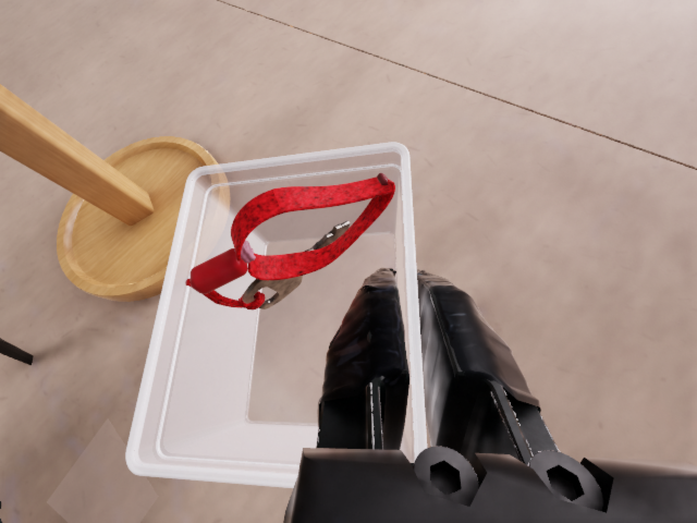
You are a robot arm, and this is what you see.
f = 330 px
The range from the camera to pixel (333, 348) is 7 centimetres.
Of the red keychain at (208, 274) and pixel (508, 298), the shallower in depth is the red keychain at (208, 274).
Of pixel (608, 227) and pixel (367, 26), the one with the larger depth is pixel (367, 26).
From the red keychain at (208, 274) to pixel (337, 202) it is 4 centimetres.
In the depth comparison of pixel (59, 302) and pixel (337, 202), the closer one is pixel (337, 202).
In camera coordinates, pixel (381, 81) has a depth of 25 centimetres.
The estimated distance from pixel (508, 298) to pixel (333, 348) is 14 centimetres.
